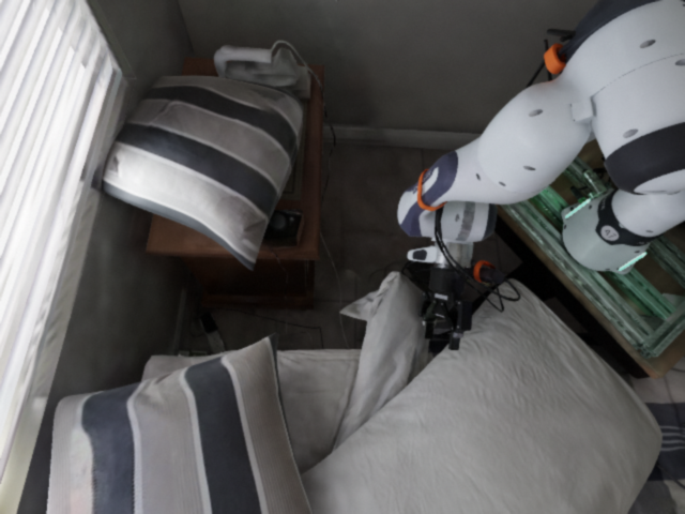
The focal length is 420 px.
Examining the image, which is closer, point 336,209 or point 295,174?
point 295,174

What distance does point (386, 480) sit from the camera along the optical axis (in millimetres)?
725

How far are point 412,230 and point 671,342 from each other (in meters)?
0.595

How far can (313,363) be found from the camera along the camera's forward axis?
945mm

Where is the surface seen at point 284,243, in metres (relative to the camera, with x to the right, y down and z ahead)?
(-0.143, -0.033, 1.022)

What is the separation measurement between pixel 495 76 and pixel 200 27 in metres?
1.077

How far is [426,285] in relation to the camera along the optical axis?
1591 millimetres

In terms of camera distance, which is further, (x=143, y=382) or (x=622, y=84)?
(x=143, y=382)

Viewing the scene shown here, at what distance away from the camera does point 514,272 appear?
1.110 metres

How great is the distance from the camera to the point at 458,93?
166.6cm

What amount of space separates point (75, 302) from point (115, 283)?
0.534ft

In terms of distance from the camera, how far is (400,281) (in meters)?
0.999

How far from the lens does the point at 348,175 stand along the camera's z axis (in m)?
1.887

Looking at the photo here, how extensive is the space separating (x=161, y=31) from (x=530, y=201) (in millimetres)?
1126

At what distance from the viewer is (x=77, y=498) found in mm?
609

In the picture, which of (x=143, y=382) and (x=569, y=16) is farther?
(x=569, y=16)

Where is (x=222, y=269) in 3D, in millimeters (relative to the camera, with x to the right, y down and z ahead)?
(-362, 37, 1252)
